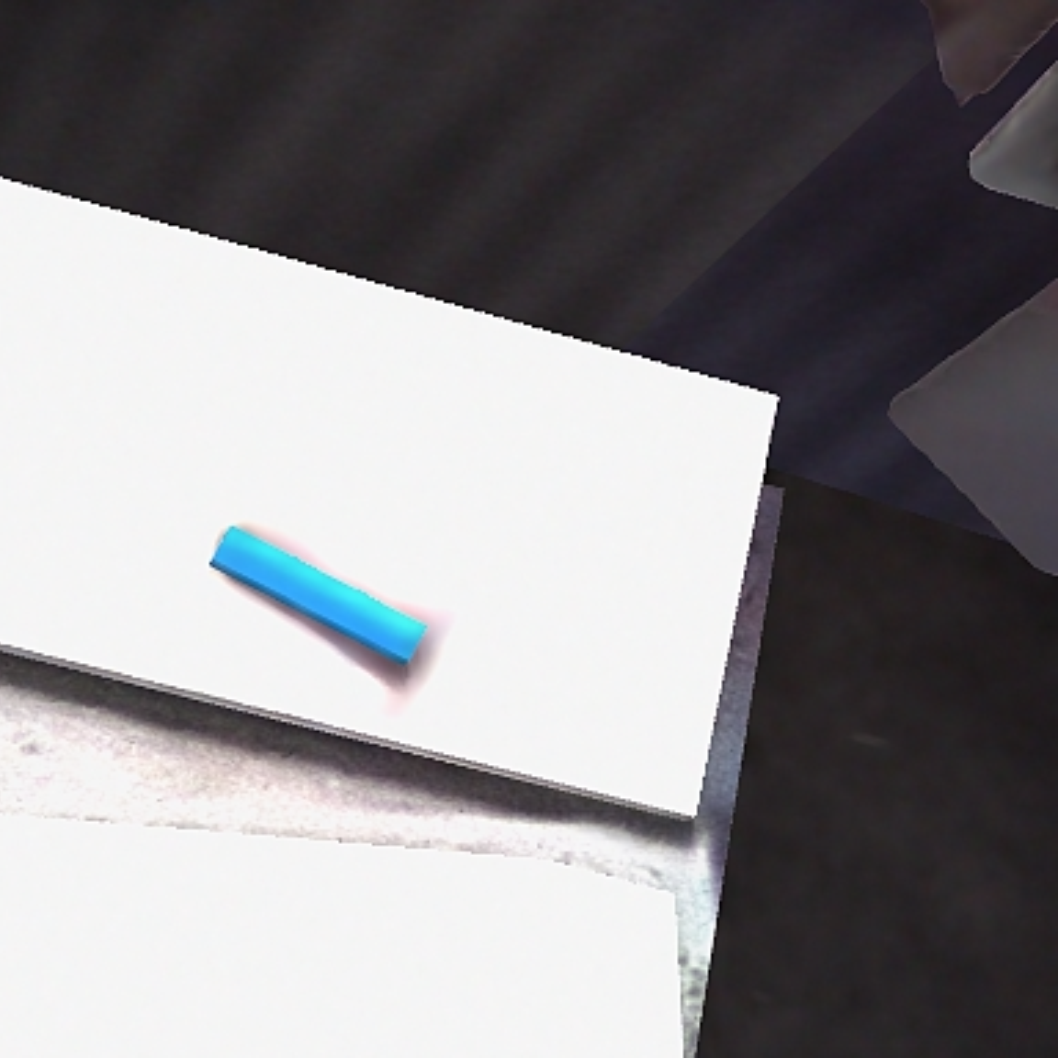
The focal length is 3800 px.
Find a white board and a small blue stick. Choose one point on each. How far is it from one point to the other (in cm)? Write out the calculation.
White board: at (356, 400), depth ≈ 181.3 cm
Small blue stick: at (307, 590), depth ≈ 176.6 cm
Offset across the image ≈ 9.3 cm
Depth offset = 181.3 - 176.6 = 4.7 cm
Total distance = sqrt(offset across the image^2 + depth offset^2) = sqrt(9.3^2 + 4.7^2) = 10.4 cm
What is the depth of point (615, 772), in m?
1.795
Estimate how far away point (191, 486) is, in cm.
177.7
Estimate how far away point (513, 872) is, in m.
1.772
